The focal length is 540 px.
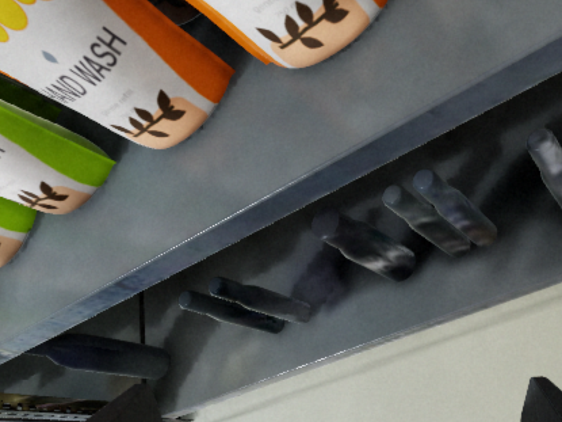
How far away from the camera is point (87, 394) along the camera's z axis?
1.17 metres

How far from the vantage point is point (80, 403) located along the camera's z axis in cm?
94.1

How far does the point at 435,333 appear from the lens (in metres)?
0.77

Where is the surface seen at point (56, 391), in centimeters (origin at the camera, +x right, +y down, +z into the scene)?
(-47.8, 41.1, 124.8)

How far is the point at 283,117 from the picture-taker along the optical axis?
437 mm

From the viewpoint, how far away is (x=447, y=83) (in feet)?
1.13

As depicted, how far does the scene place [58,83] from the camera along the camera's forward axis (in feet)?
1.48

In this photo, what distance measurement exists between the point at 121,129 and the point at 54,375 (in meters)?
0.97

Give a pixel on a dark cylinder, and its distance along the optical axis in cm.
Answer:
[289,307], 80.2 cm

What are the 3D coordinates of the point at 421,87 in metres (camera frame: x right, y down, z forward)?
(0.095, -0.076, 0.357)

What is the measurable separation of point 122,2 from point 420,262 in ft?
1.61

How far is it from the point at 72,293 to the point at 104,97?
0.661 feet

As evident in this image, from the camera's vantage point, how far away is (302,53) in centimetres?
40.9

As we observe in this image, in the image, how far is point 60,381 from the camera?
125.0 cm
